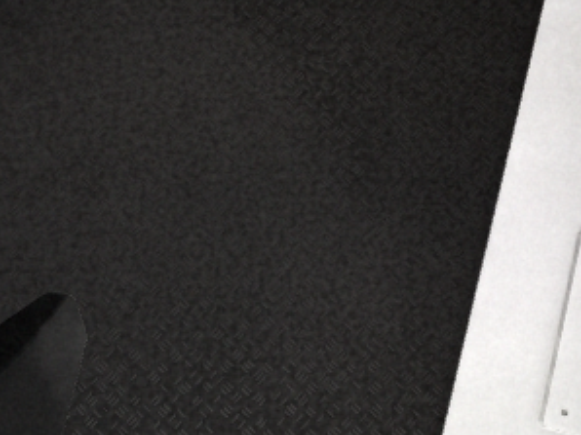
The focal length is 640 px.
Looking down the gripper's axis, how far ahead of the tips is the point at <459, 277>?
204 millimeters
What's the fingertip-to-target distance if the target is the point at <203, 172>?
289 millimeters
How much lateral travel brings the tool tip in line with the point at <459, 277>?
right: 62 millimeters
